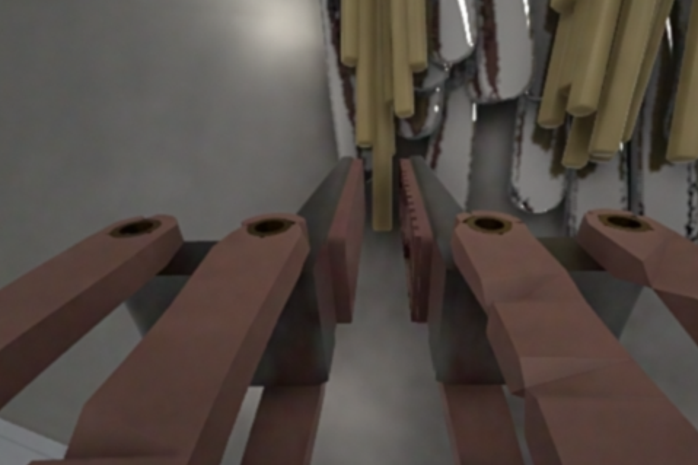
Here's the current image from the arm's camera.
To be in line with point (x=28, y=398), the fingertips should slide 204 millimetres left.
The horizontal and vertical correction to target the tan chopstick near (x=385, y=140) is 1 millimetre right and 13 millimetres up.
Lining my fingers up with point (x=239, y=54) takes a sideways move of 62 millimetres left.
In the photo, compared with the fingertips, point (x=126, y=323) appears lower.
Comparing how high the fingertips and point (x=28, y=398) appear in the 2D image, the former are higher.
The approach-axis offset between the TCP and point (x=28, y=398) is 18 millimetres.
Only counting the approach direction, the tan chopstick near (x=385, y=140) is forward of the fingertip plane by 15 millimetres.
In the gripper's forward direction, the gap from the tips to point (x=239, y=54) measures 63 millimetres.
